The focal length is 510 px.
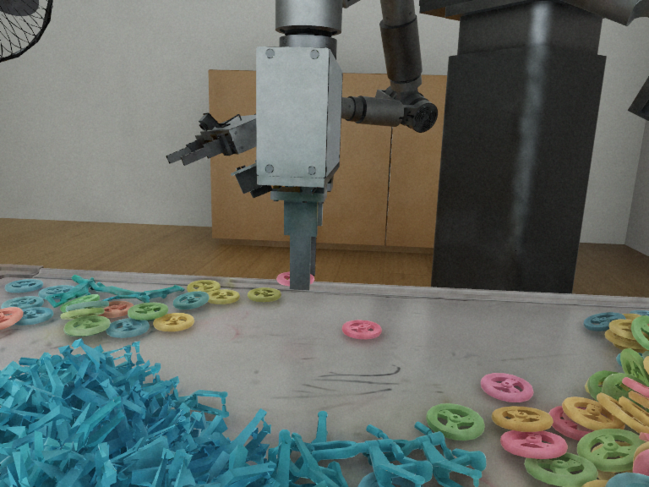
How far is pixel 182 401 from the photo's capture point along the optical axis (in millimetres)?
273

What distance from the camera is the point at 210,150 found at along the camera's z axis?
2.879 ft

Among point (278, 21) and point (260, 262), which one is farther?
point (260, 262)

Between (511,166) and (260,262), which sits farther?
(260,262)

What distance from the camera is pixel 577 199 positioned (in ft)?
2.378

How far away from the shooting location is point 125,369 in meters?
0.303

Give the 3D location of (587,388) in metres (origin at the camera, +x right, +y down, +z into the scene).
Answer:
(0.161, 0.088, 0.311)

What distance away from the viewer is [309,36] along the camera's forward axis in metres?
0.351

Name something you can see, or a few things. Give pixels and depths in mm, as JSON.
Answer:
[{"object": "yellow disc", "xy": [518, 416], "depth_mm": 270}, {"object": "green wheel", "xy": [80, 330], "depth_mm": 359}, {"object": "yellow-green wheel", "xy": [269, 292], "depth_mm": 464}, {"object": "pink disc", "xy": [511, 396], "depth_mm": 297}]

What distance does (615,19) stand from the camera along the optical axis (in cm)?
30.5

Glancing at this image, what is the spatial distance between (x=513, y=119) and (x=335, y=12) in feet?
1.257

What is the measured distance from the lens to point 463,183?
2.414ft

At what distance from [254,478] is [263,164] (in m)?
0.189

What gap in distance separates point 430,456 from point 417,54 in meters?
1.052

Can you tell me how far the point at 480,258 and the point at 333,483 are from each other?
1.855 ft

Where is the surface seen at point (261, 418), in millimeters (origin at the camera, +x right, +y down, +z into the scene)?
(-28, 78, 227)

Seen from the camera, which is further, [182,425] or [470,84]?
[470,84]

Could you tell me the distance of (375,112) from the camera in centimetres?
111.5
